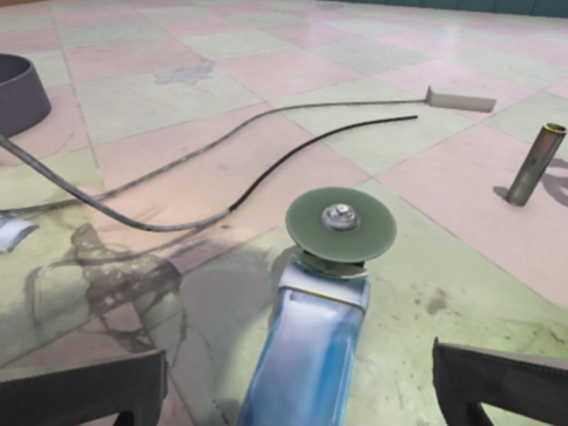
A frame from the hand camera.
Work out how far the blue angle grinder @ (349,224) is from the camera's viewpoint. (Unit: m) 0.230
Work out how far point (519,196) is from the camera's viewpoint. (Unit: m) 0.370
Work out how far point (335,272) is from the camera's viewpoint. (Unit: m) 0.226
Work out how far point (88,401) is from the camera's viewpoint. (Unit: m) 0.062
